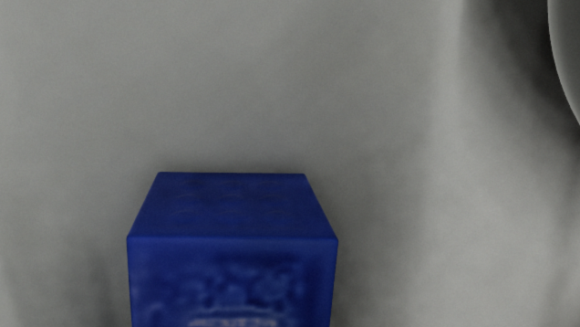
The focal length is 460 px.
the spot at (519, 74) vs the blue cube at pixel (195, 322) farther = spot at (519, 74)
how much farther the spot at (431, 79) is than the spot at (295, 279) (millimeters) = 47
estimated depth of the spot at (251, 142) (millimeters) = 165
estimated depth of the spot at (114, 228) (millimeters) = 168
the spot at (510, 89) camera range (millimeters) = 171
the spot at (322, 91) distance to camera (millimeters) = 163
